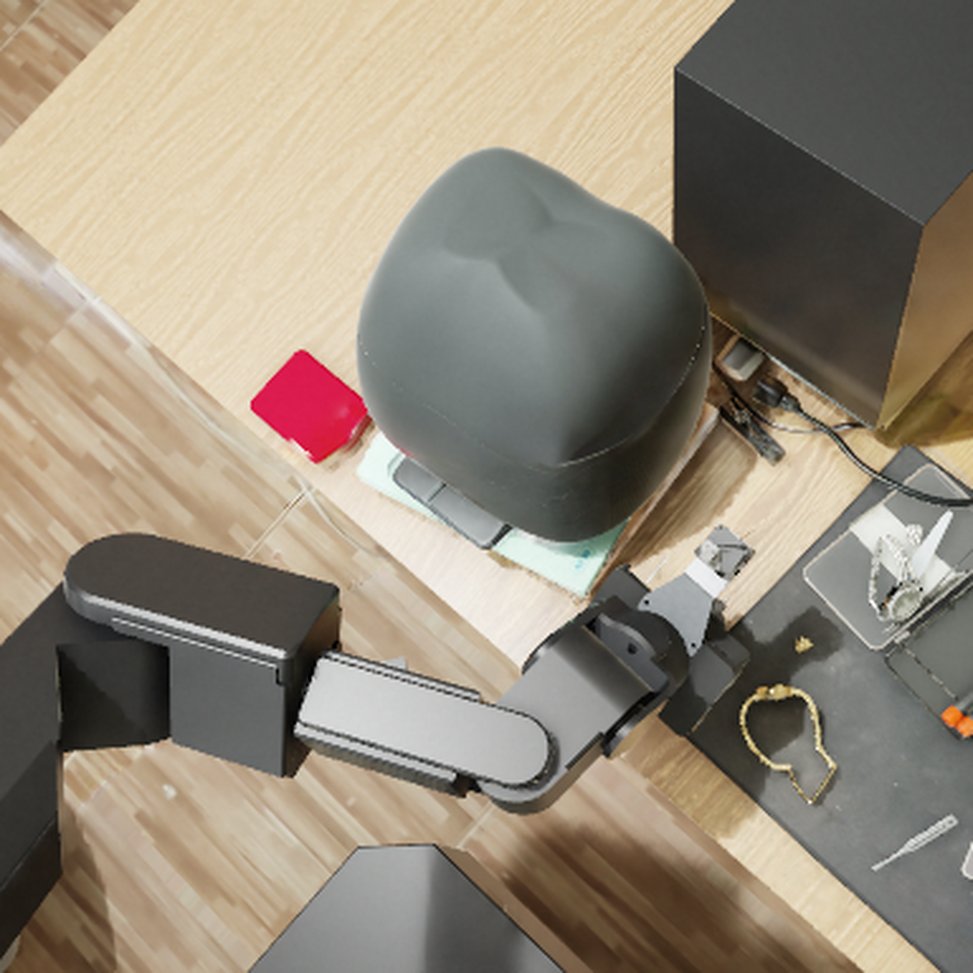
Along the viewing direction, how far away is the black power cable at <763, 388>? 1010 millimetres
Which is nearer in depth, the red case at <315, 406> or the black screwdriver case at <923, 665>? the black screwdriver case
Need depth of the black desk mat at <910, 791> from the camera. 923 millimetres
